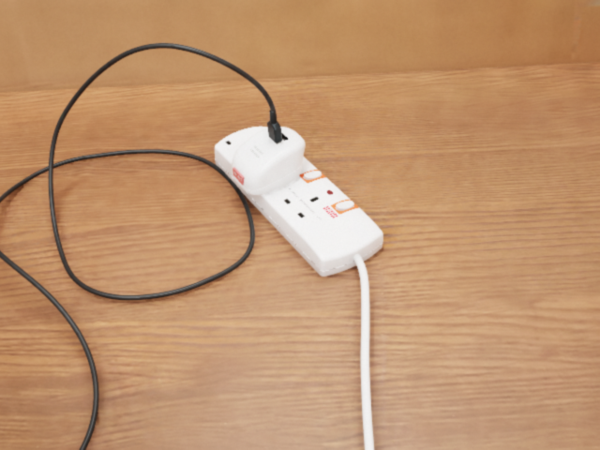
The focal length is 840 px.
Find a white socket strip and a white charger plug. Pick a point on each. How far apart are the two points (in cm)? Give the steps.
White socket strip: at (311, 195), depth ~ 77.8 cm
White charger plug: at (252, 162), depth ~ 77.4 cm
Offset across the image ~ 6.2 cm
Depth offset = 77.8 - 77.4 = 0.4 cm
Straight-line distance = sqrt(offset across the image**2 + depth offset**2) = sqrt(6.2**2 + 0.4**2) = 6.2 cm
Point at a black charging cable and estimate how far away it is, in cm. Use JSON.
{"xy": [9, 263], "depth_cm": 71.1}
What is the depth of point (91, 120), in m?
0.926
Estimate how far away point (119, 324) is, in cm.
70.7
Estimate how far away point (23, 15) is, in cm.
92.7
